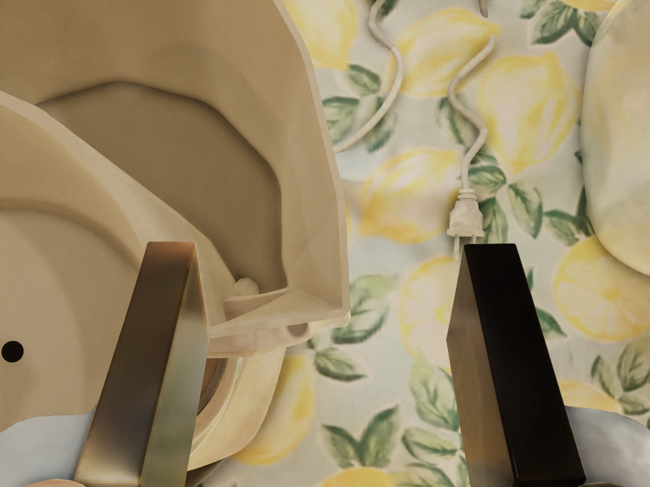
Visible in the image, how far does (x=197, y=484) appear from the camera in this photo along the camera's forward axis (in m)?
0.450

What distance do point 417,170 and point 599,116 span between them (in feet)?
0.408

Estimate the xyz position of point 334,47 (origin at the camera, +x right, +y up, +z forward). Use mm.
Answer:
(7, 140, 489)

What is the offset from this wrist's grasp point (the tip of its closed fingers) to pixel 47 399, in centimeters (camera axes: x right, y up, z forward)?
(-10.2, -5.0, 14.7)

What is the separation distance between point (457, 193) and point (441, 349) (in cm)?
10.8

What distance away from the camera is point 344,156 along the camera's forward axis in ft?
1.567

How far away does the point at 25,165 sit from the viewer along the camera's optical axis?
0.751 feet

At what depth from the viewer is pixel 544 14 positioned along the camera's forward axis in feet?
1.632

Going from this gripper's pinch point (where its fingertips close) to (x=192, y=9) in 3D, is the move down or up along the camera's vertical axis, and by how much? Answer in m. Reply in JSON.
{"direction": "up", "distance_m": 0.099}

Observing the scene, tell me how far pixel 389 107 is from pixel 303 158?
0.279 m

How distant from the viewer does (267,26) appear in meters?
0.197

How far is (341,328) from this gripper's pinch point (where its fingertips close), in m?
0.371

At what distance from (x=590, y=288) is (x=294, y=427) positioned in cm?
22.7

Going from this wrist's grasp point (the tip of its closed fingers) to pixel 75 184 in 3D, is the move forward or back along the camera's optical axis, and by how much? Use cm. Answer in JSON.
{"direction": "forward", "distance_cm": 12.4}

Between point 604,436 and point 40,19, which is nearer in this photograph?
point 604,436

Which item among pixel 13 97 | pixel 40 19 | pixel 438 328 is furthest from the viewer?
pixel 438 328

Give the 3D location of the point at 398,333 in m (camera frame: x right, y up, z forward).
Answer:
(0.050, -0.062, 0.474)

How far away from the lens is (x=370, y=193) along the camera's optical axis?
1.548ft

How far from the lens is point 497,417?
7.7cm

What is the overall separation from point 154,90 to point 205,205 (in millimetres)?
68

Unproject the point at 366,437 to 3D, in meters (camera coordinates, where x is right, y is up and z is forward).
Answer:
(0.028, -0.131, 0.466)

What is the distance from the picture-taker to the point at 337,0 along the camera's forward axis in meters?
0.492

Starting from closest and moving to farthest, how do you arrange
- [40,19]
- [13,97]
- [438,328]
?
[13,97] < [40,19] < [438,328]

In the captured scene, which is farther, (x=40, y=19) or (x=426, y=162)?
(x=426, y=162)

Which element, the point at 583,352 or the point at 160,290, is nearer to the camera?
the point at 160,290

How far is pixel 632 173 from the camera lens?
1.312ft

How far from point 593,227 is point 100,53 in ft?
1.121
